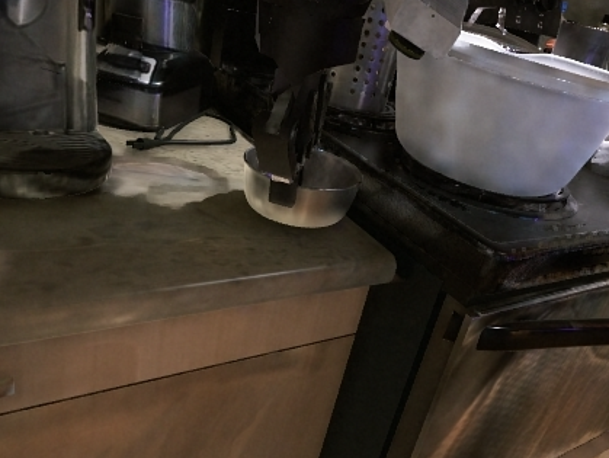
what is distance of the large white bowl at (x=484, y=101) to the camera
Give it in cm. 46.7
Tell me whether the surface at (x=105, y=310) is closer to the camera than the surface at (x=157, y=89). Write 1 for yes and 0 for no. 1
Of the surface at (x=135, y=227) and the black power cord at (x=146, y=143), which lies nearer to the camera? surface at (x=135, y=227)
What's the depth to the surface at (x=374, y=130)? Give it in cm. 71.9
